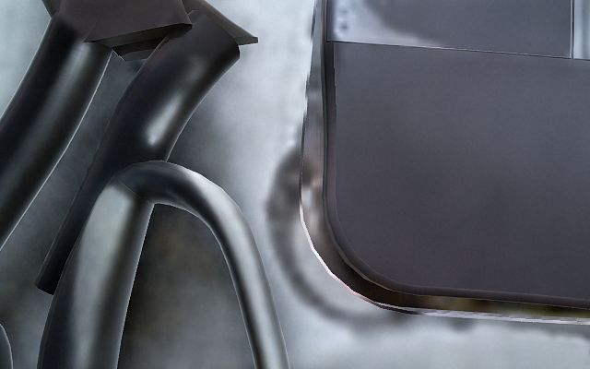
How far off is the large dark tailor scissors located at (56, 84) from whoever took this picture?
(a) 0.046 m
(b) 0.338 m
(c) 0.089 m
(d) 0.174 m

c

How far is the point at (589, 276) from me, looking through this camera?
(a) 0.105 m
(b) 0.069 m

a

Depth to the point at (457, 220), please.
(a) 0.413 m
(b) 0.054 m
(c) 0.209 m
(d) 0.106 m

d

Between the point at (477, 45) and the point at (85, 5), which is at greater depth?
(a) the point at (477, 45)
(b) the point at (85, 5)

a

